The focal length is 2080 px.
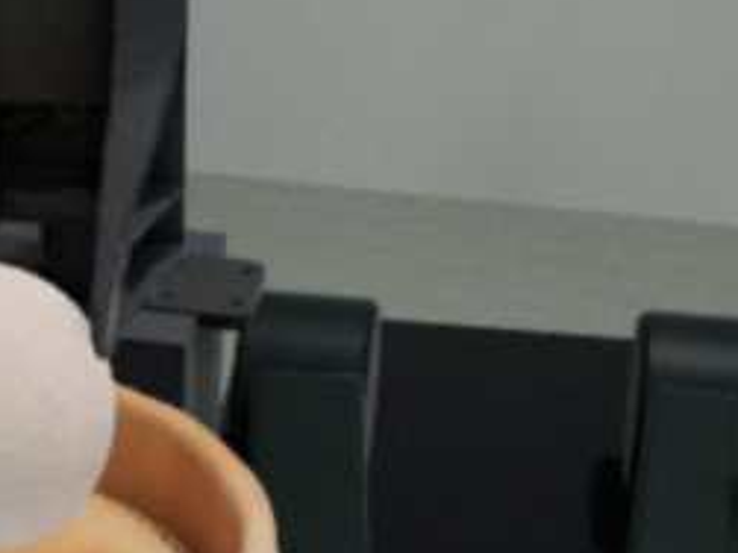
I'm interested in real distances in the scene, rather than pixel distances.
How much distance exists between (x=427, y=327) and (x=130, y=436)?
915 millimetres

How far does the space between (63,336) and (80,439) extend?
30 millimetres

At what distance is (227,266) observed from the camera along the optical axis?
1.25 m

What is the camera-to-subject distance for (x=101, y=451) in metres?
0.60

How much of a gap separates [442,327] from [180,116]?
108.2 cm

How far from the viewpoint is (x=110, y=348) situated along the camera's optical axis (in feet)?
2.01

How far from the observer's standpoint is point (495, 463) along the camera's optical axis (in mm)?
1535

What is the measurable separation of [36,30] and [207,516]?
22.4cm

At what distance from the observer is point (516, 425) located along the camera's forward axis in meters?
1.58

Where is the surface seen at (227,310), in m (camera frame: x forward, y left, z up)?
(1.198, 0.081, -0.019)

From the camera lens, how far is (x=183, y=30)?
628 mm

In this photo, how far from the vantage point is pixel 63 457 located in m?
0.58

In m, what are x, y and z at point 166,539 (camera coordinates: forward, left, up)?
(0.796, 0.078, -0.101)

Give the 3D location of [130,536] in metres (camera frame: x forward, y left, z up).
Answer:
(0.794, 0.091, -0.100)

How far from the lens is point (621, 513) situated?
58.45 inches

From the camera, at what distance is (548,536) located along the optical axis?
145.4 cm

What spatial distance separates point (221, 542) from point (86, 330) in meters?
0.18
